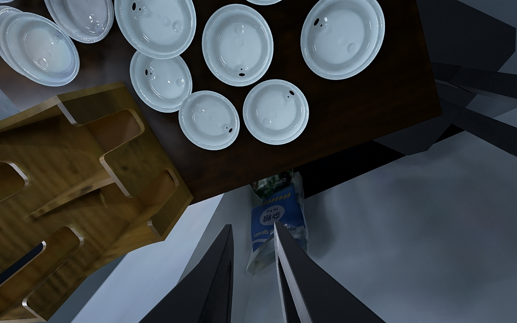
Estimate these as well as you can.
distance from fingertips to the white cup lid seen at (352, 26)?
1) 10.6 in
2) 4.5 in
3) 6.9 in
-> 1) 10.6 in
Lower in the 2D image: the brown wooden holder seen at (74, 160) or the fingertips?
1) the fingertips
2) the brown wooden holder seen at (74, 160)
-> 1) the fingertips
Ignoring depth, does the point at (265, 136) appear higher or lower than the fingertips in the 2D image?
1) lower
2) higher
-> 2) higher
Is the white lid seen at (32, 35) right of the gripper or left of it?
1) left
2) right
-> 1) left
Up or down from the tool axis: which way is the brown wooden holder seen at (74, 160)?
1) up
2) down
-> 2) down
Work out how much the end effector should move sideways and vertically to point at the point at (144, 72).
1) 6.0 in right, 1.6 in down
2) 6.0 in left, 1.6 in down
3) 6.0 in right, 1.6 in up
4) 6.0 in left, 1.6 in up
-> 4) 6.0 in left, 1.6 in up
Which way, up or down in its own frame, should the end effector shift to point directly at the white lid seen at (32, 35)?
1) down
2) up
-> 2) up
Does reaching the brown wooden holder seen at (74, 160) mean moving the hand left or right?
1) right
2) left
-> 2) left
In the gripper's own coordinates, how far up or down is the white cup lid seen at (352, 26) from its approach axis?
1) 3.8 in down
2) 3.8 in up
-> 2) 3.8 in up
